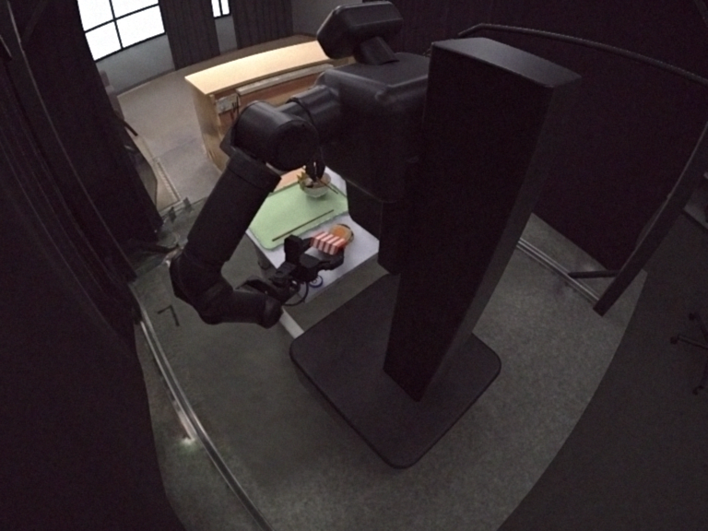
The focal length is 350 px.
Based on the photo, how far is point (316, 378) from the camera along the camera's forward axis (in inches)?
44.91

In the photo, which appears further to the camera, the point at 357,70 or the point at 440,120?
the point at 357,70

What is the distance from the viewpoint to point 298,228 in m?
1.170

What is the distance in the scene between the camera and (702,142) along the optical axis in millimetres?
803

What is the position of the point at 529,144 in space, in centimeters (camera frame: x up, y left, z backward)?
(14.8, -21.4, -36.9)

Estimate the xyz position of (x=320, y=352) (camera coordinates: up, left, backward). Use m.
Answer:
(-0.310, 0.120, -1.205)

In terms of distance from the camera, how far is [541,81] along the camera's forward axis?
0.314 meters

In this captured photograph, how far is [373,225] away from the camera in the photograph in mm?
713

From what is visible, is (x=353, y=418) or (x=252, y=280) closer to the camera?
(x=252, y=280)

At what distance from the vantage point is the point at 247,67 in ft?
7.283

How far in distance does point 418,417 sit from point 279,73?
7.345 ft

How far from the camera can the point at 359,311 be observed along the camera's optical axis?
1.320 meters

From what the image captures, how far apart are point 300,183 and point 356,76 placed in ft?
2.409

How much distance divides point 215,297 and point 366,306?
32.66 inches

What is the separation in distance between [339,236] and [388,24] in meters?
0.693

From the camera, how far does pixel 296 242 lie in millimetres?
876
